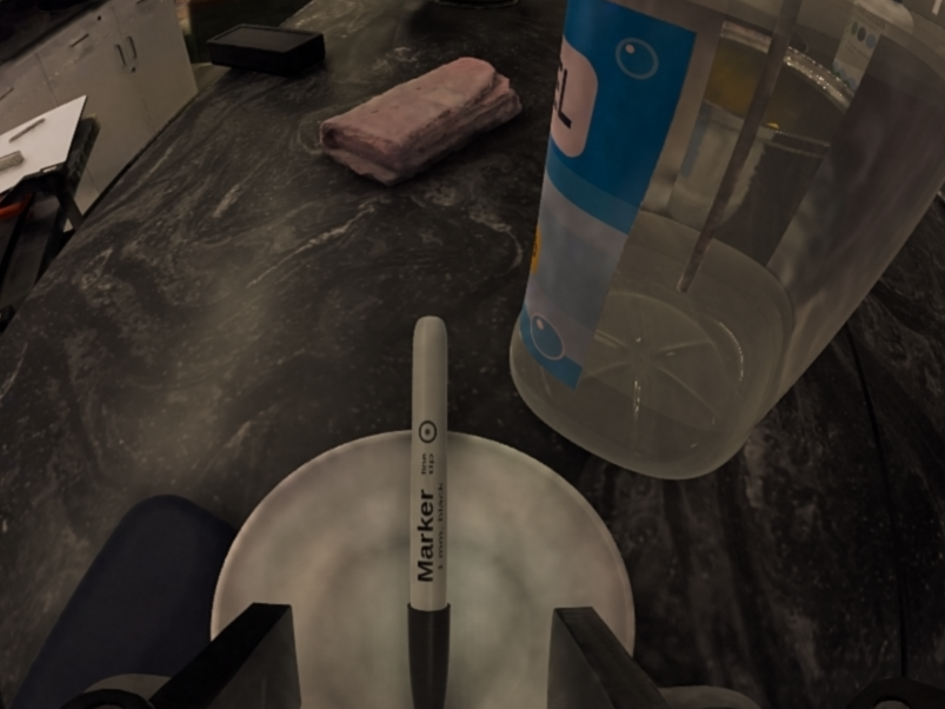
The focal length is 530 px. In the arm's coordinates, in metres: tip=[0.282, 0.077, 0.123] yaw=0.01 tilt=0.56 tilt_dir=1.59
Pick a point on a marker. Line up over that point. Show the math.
Marker: pixel (434, 596)
Going straight down, the gripper lands at: (432, 668)
Offset right in the picture ≈ 0.000 m
Offset up in the picture ≈ 0.021 m
Picture right, in the arm's axes = (cos(yaw), sin(yaw)) = (cos(0.01), sin(0.01)) = (1.000, 0.010)
Picture up, in the arm's axes = (-sin(yaw), cos(yaw)) = (-0.010, 1.000)
Move = offset right · picture right + offset up · picture up = 0.000 · (1.000, 0.010) + 0.021 · (-0.010, 1.000) = (0.000, 0.021) m
Target = tip + move = (0.282, 0.077) + (0.000, 0.021) = (0.282, 0.098) m
Length of the move = √(0.000² + 0.021²) = 0.021 m
Already lined up (within 0.02 m)? 0.021 ≥ 0.02, so no
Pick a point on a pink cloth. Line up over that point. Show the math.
Pink cloth: pixel (399, 127)
Going straight down, the gripper lands at: (432, 668)
Offset right in the picture ≈ -0.024 m
Offset up in the picture ≈ 0.281 m
Picture right, in the arm's axes = (cos(yaw), sin(yaw)) = (cos(0.01), sin(0.01)) = (1.000, 0.010)
Picture up, in the arm's axes = (-sin(yaw), cos(yaw)) = (-0.010, 1.000)
Move = offset right · picture right + offset up · picture up = -0.024 · (1.000, 0.010) + 0.281 · (-0.010, 1.000) = (-0.027, 0.281) m
Target = tip + move = (0.282, 0.077) + (-0.027, 0.281) = (0.255, 0.358) m
Length of the move = √((-0.027)² + 0.281²) = 0.282 m
Already lined up (within 0.02 m)? 0.282 ≥ 0.02, so no
